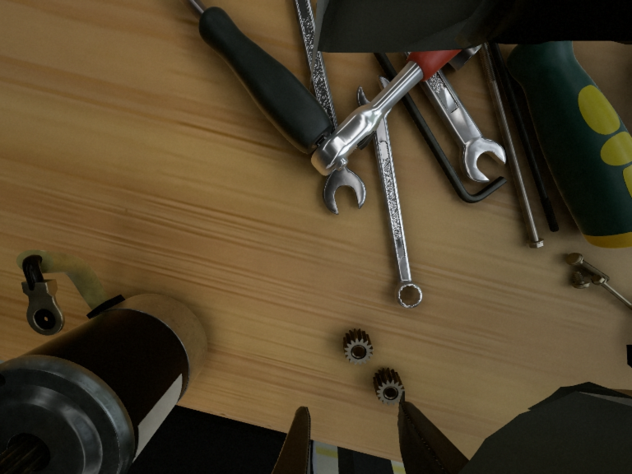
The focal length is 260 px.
1. Estimate the distance from the camera to the long bolt located at <526, 206>.
The camera is 6.0 inches from the long bolt located at <526, 206>.
2. Is the combination wrench located at <401, 268> more than 3 inches from where the picture was taken?
yep
3. In this image, is the dark handled driver located at <243, 55> over 2.3 inches away from the camera?
yep
4. The open ended wrench located at <460, 125> is how far from the camera?
About 5.8 inches from the camera.
5. Estimate depth: the red handled ratchet wrench located at <365, 118>.
It's roughly 5.1 inches from the lens.
6. Compute the depth of point <228, 295> in camera coordinates.
I'd estimate 6.9 inches.
7. Next: point <606, 341> or point <165, 470>, which is closer to the camera?
It looks like point <606, 341> is nearer.
